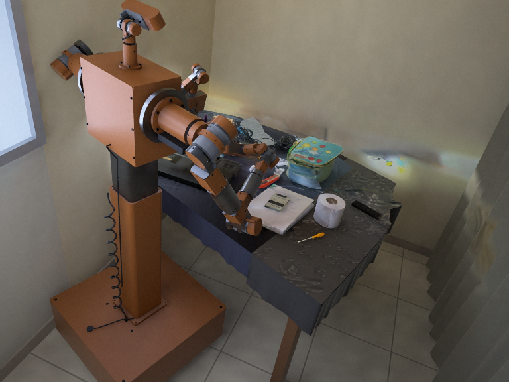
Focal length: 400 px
1. Give your best guess for how wide the white toilet paper roll is. Answer in meters. No need to be exact.
0.1 meters.
2. How much is the distance from the black remote control at (377,215) to the colourful lunch bag at (315,148) (meters)? No need to be exact.
0.4 meters.
3. Is the colourful lunch bag at (315,148)'s width under 0.14 meters? Answer yes or no.
No.
4. How distant is the white toilet paper roll at (325,215) from the silver hard drive at (280,199) (meters)? No need to be exact.
0.2 meters.
